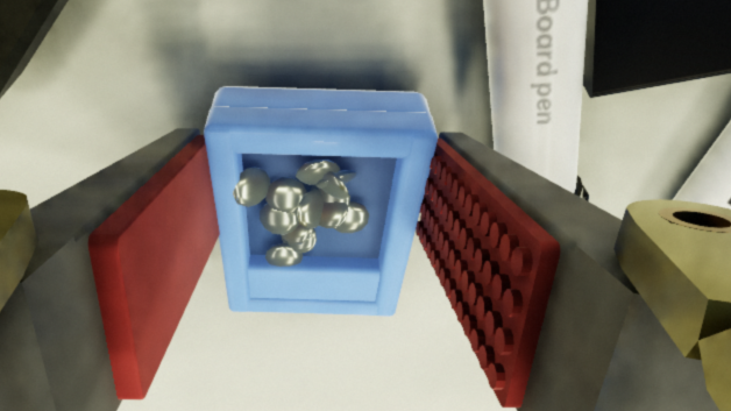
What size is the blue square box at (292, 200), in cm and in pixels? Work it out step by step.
Actual size ≈ 4.2 cm
Endpoints: (214, 198), (421, 204)
Apparent size = √((421 − 214)² + (204 − 198)²) = 207 px
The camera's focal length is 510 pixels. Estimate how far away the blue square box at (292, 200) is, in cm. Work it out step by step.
Depth = focal length × actual size ÷ apparent size = 510 × 4.2 ÷ 207 = 10.3 cm
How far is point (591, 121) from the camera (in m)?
0.112
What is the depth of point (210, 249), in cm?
10.0
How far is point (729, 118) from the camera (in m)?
0.111
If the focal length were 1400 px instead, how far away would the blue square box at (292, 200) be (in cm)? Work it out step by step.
Depth = focal length × actual size ÷ apparent size = 1400 × 4.2 ÷ 207 = 28.4 cm
